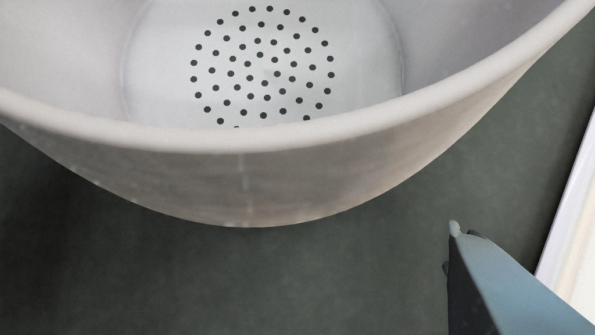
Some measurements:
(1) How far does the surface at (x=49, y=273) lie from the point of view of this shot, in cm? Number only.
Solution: 18.1
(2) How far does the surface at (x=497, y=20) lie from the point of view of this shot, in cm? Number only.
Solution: 14.6
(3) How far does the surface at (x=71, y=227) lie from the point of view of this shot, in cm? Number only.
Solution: 18.5
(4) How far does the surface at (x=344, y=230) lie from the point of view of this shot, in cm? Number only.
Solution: 18.5
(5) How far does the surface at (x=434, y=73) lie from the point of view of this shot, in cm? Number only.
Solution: 17.4
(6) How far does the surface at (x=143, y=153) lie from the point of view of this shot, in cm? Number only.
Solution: 7.7
